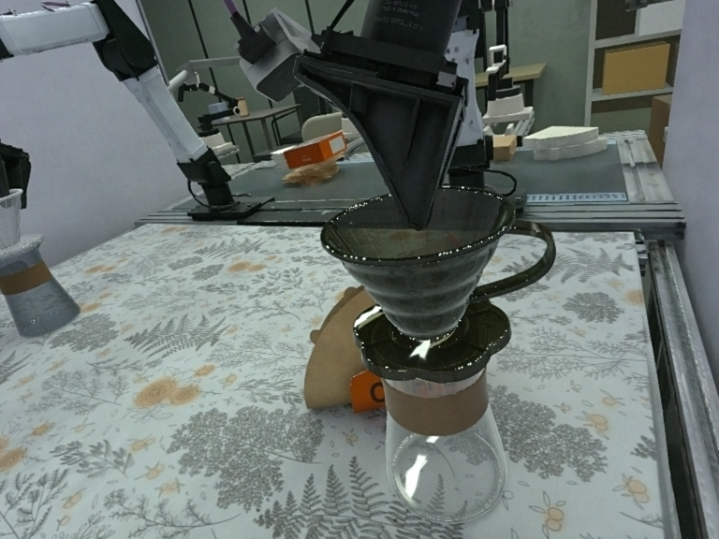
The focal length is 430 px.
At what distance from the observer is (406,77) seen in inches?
10.06

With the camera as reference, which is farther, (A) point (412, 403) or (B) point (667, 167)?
(B) point (667, 167)

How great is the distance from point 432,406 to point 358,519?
121 mm

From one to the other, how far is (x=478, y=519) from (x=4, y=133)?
1.143 m

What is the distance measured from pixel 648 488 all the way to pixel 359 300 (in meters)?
0.251

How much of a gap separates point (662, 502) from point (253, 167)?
152.8cm

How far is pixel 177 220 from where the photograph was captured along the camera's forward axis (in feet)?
3.659

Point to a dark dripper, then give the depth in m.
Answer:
(442,302), 0.221 m

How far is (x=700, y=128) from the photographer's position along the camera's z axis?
560 millimetres

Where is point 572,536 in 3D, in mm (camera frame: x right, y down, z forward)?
(137, 171, 272)

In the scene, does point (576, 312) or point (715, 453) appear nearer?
point (715, 453)

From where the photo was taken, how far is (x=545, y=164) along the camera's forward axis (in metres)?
0.965

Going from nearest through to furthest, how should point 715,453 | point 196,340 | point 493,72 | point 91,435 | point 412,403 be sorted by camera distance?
1. point 412,403
2. point 715,453
3. point 91,435
4. point 196,340
5. point 493,72

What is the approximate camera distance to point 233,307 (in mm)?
631

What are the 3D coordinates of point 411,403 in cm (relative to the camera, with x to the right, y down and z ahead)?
(3.2, 8.2, 26.0)

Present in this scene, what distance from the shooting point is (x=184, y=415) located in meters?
0.440

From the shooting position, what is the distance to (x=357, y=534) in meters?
0.298

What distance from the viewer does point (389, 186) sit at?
0.267 meters
